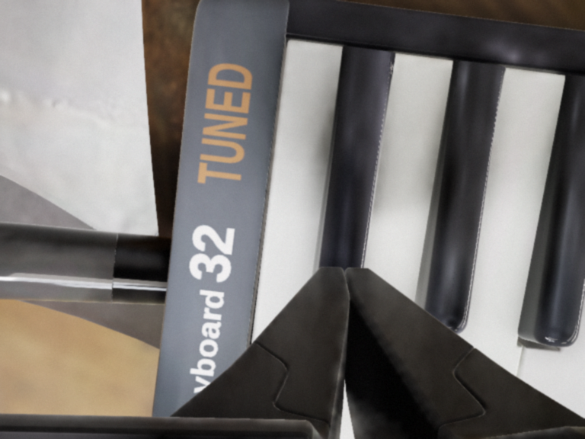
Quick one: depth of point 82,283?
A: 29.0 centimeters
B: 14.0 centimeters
B
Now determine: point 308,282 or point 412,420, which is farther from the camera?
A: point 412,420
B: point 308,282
B
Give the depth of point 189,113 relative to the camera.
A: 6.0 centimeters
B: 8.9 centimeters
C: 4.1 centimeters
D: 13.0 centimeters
D
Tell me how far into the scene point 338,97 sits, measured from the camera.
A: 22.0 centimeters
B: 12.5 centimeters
B
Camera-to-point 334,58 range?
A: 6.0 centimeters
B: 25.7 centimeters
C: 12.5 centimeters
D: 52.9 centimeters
C
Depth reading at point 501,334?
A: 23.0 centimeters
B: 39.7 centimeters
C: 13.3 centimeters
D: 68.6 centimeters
C
